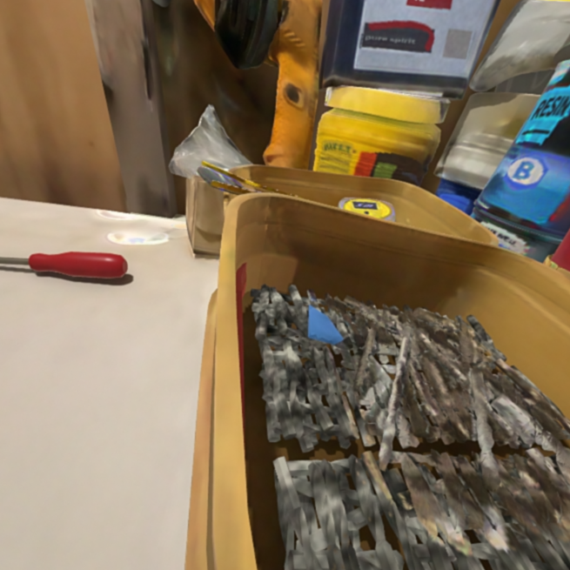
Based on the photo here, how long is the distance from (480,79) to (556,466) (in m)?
0.379

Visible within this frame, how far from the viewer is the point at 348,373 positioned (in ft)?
0.413

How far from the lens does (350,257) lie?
0.539ft

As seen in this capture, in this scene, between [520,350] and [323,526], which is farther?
[520,350]

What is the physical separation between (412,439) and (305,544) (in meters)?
0.068

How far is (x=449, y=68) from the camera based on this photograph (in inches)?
12.62

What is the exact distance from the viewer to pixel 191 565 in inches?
2.19

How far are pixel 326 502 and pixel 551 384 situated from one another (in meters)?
0.164

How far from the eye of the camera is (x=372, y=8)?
290 millimetres

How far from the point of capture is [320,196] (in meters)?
0.307

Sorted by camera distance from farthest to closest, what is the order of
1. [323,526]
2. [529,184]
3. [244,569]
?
[529,184], [323,526], [244,569]

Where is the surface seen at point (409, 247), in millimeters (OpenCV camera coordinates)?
(75, -22, 171)

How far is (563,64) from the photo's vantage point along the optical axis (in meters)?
0.231

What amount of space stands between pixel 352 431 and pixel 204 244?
0.872 ft

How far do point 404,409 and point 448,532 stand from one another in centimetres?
4.3

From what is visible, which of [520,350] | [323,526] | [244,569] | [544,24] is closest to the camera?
[244,569]

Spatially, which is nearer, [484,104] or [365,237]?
[365,237]

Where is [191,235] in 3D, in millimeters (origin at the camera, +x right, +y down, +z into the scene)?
(-115, -58, 322)

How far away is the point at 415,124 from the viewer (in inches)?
12.85

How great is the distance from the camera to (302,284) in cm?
16.8

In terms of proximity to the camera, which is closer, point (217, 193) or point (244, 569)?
point (244, 569)

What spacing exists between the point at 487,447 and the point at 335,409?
0.060 metres

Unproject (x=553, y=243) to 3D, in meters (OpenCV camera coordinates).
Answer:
(0.230, -0.034, 0.248)
